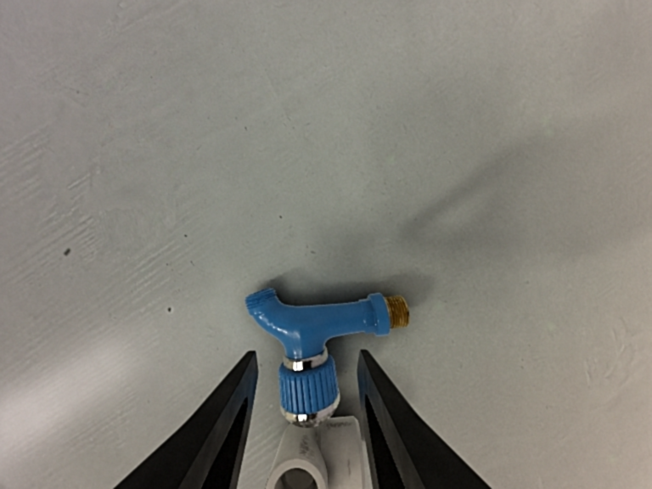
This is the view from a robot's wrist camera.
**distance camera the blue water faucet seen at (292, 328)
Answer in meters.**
0.13 m from the camera.

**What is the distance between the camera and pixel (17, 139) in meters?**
The camera is 0.15 m from pixel (17, 139).

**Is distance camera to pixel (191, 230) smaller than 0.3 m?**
Yep

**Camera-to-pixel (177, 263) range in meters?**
0.16 m from the camera.

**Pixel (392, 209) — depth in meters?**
Pixel (392, 209) sits about 0.16 m away.

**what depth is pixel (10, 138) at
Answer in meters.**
About 0.15 m from the camera.

